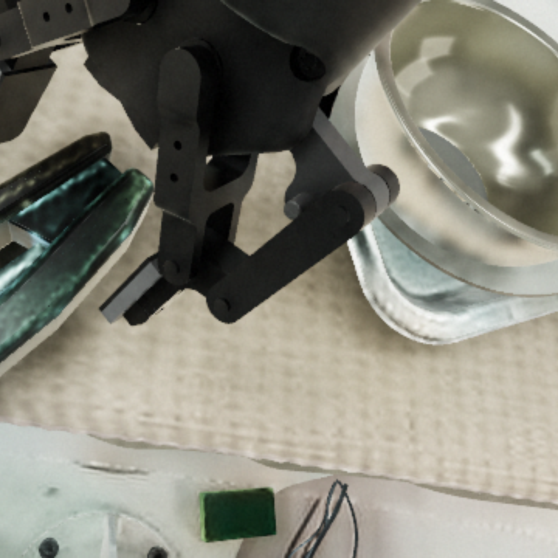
[INFO] the green block @ (239, 523) real-world length: 114 millimetres
